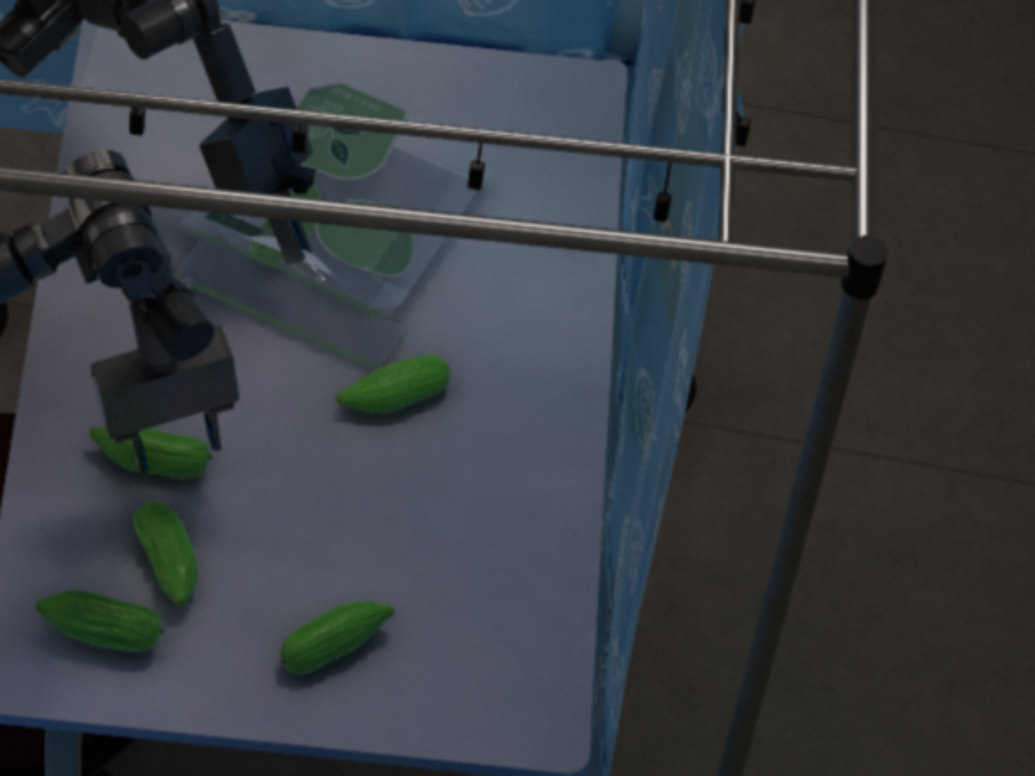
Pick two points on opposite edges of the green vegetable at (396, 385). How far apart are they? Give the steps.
Actual size ≈ 12.6 cm
Endpoints: (347, 405), (449, 365)
Size in pixels = sqrt((449 - 347)^2 + (405 - 365)^2) = 110 px
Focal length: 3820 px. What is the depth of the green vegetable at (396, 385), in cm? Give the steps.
Depth = focal length * actual size / size in pixels = 3820 * 12.6 / 110 = 437.6 cm
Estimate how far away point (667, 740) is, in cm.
490.1
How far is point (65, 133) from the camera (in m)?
4.488
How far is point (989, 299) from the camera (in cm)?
538.5
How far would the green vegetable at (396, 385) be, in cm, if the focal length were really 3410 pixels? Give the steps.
Depth = focal length * actual size / size in pixels = 3410 * 12.6 / 110 = 390.6 cm
